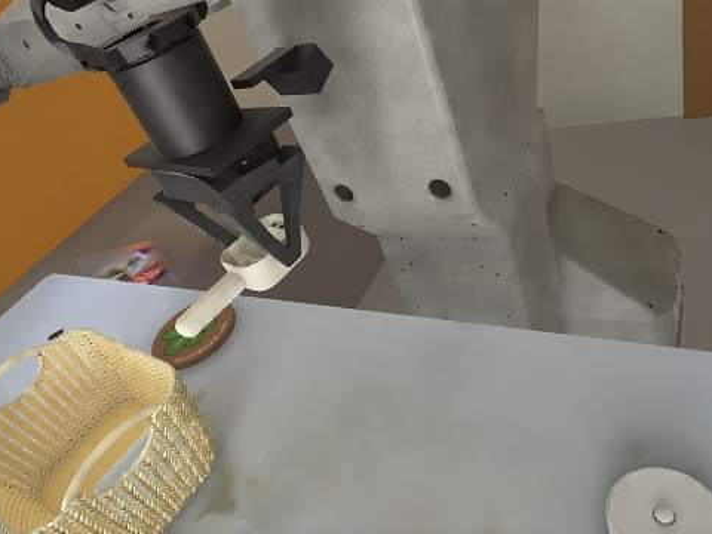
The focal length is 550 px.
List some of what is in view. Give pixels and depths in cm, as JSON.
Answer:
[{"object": "yellow woven basket", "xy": [67, 506], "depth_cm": 34.2}]

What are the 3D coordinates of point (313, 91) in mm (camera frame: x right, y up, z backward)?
(-29, 121, -376)

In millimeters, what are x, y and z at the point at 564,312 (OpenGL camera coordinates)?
(352, -76, -919)

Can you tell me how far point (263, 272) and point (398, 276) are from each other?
42.6 centimetres

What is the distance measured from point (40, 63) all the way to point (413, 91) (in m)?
0.534

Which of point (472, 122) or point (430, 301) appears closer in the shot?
point (472, 122)

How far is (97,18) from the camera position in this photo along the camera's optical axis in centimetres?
66.5

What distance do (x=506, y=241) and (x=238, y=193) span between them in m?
0.411

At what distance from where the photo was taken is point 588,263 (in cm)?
88.4

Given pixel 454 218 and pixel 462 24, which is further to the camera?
pixel 454 218

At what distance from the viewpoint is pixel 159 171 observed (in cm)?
33.6

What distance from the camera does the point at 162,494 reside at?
39.9 centimetres

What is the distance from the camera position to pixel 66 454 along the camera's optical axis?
0.516m

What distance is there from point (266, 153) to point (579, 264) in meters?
0.682

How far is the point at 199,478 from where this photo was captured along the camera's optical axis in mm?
429

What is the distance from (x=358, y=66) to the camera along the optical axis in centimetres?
49.7

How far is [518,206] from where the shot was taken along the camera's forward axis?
667 mm

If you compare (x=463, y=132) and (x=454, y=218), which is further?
(x=454, y=218)
